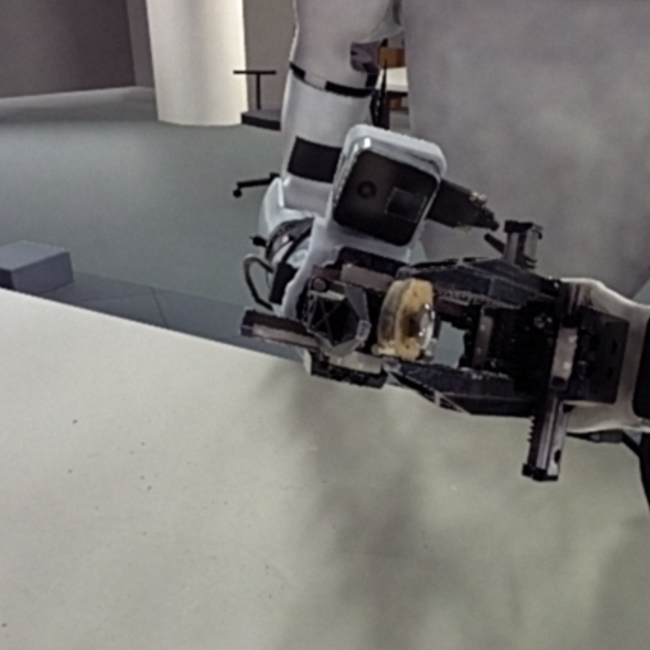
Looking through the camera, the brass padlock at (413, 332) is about 20.7 centimetres away.
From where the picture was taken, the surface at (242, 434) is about 45.6 centimetres away.
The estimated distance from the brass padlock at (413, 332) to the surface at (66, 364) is 40.8 centimetres.
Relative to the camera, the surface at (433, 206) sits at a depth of 34.0 centimetres.
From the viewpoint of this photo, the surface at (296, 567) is 34.3 centimetres away.
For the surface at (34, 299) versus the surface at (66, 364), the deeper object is the surface at (34, 299).
